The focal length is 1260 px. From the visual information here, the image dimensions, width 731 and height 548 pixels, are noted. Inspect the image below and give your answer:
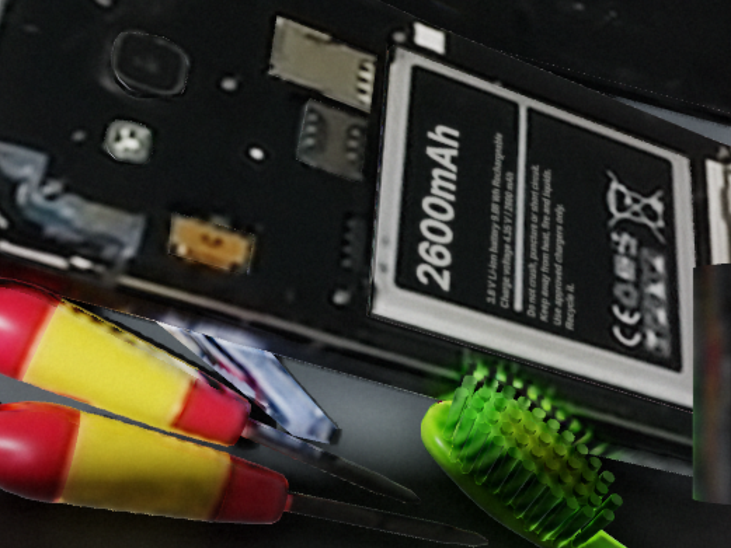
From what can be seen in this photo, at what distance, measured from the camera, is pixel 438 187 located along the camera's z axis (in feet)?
0.710

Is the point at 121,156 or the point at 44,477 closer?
the point at 44,477

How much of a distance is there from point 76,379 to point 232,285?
27 millimetres

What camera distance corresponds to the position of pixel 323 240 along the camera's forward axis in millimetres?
203

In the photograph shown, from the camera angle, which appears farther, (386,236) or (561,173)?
(561,173)

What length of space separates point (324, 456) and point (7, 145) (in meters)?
0.065

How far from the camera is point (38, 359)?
0.179 m

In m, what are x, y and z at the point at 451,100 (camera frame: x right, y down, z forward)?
(0.015, -0.031, 0.226)

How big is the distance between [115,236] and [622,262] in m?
0.090

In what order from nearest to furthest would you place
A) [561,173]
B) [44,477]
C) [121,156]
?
[44,477]
[121,156]
[561,173]

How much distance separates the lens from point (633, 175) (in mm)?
236

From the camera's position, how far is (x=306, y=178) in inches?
8.16

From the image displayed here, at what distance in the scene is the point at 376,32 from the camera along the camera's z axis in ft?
0.745

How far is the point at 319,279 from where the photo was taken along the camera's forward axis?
200 mm

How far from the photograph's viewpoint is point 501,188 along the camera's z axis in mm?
222

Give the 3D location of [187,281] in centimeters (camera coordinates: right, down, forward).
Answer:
(-2.6, 0.1, 19.1)

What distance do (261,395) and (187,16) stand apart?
0.064 metres
